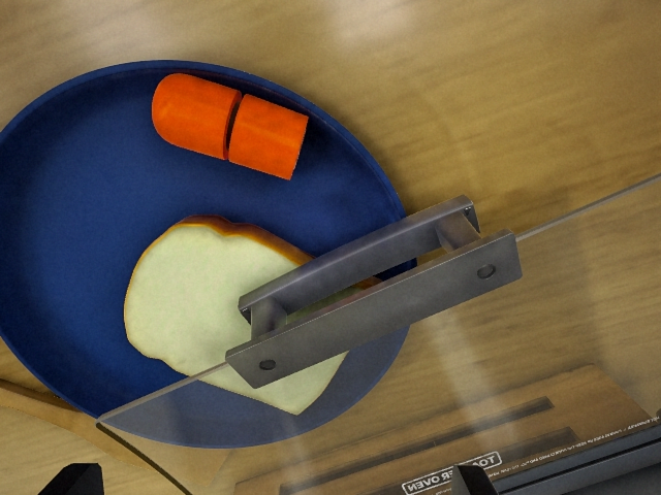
viewer distance to the point at (581, 123): 19.1 centimetres
nearer to lens (the point at (53, 399) / the point at (64, 7)): the point at (64, 7)
the point at (381, 44) camera distance: 17.3 centimetres
sensor-to-point at (20, 234) distance: 20.0 centimetres
the point at (540, 123) camera range: 19.1 centimetres
viewer distance to the point at (67, 117): 17.5 centimetres
